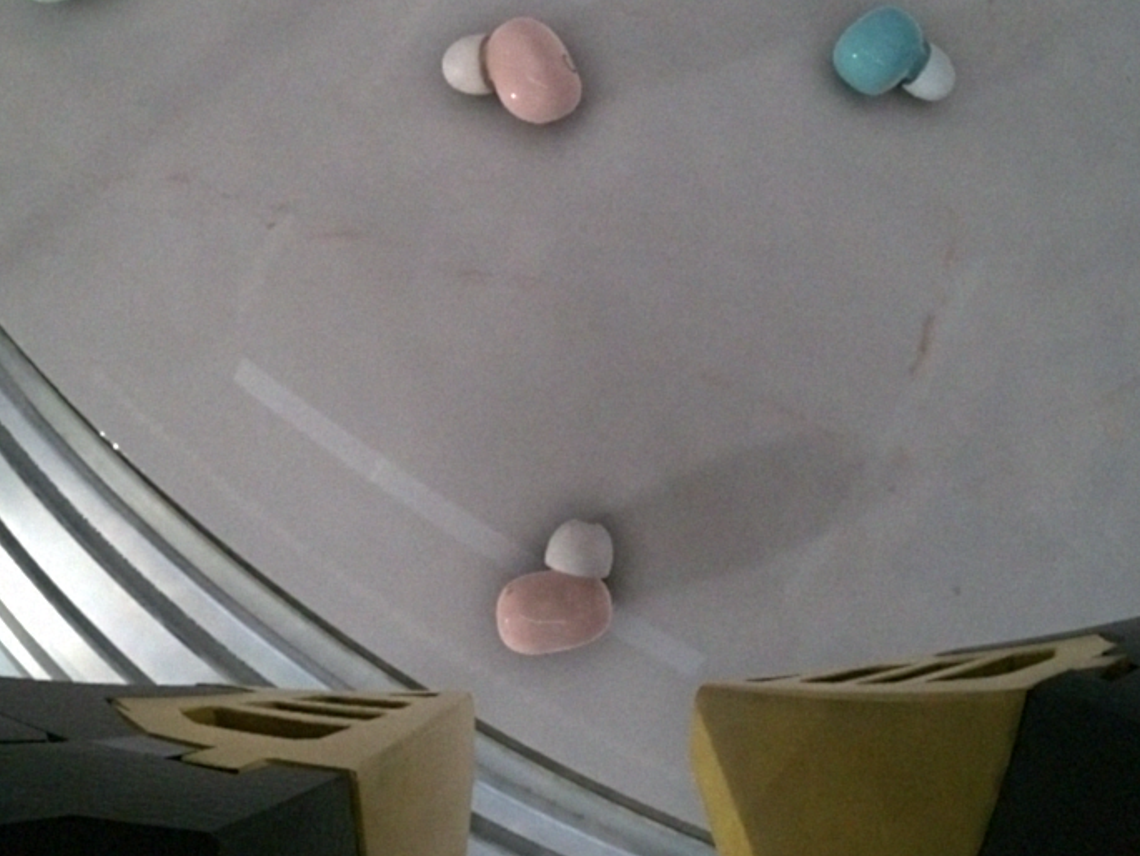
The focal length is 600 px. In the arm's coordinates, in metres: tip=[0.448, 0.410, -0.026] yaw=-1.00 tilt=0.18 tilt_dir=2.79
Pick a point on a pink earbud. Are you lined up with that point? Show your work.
Pink earbud: at (553, 602)
Spot straight below the gripper: (589, 628)
Gap right in the image ≈ -0.007 m
Gap up in the image ≈ 0.012 m
Image right, in the arm's axes = (cos(yaw), sin(yaw)) = (cos(-1.00), sin(-1.00)) = (0.540, -0.841)
Image up, in the arm's axes = (-sin(yaw), cos(yaw)) = (0.841, 0.540)
Move = gap right × image right + gap up × image up = -0.007 × (0.540, -0.841) + 0.012 × (0.841, 0.540) = (0.006, 0.012) m
New position = tip + move = (0.448, 0.410) + (0.006, 0.012) = (0.454, 0.422) m
Length of the move = √(0.006² + 0.012²) = 0.013 m
Lined up (within 0.02 m)? 0.013 < 0.02, so yes
